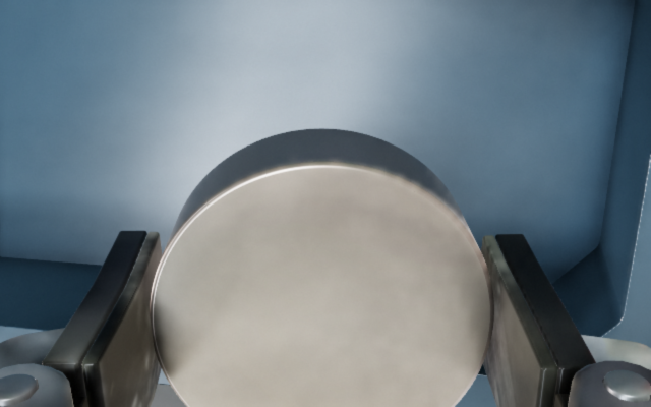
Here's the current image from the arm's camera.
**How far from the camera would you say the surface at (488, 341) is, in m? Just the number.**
0.114

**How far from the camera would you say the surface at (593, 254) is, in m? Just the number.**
0.193

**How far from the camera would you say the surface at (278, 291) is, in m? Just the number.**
0.109

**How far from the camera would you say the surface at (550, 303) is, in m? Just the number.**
0.101

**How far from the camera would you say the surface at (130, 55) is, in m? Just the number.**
0.199

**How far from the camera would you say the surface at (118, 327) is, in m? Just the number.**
0.096

